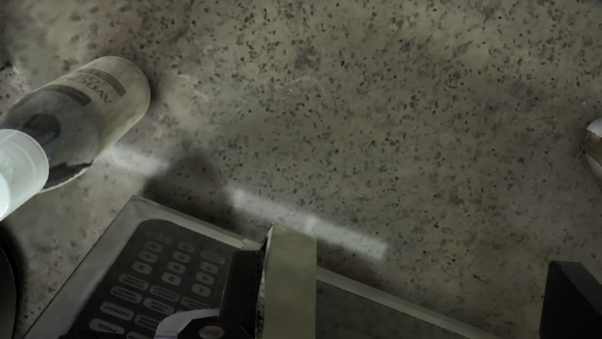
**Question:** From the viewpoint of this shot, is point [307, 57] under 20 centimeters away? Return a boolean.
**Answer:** False

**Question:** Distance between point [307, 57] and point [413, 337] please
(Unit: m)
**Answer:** 0.207 meters

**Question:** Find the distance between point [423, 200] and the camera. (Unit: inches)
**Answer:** 19.9 inches

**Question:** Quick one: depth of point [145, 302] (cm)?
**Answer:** 36.7 centimeters

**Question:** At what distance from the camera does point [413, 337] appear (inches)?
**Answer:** 17.8 inches

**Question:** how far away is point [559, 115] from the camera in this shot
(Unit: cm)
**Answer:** 48.2 centimeters

